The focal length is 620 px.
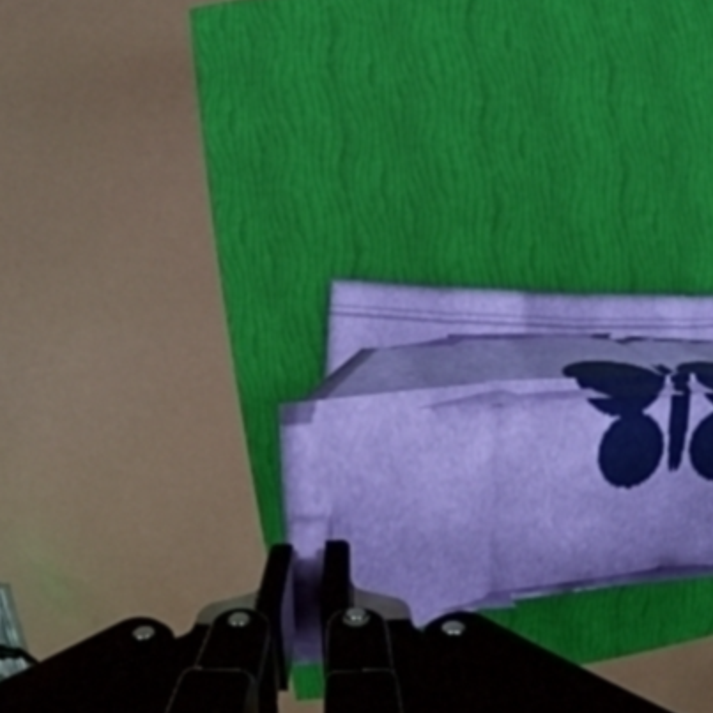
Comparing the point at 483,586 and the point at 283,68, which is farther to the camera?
the point at 283,68

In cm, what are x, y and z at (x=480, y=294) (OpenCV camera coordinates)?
(6.8, -3.5, 34.0)

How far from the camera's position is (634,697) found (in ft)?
0.27

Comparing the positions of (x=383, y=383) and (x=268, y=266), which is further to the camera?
(x=268, y=266)

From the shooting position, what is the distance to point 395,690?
8.5 centimetres

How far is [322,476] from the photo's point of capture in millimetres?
168

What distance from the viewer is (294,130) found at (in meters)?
0.33

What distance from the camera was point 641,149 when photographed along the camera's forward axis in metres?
0.33

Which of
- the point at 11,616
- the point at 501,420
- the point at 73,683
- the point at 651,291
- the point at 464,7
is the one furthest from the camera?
the point at 11,616

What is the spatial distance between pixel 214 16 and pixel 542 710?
0.36 metres

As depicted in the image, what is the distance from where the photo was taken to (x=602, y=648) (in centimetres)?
37.8

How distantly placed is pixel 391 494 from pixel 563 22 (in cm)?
29.8

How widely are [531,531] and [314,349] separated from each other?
0.582 ft

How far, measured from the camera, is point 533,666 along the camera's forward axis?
0.09 meters

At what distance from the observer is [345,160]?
0.33 m

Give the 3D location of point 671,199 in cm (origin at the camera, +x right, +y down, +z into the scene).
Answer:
(18.8, -9.8, 33.5)

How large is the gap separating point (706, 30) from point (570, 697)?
400mm
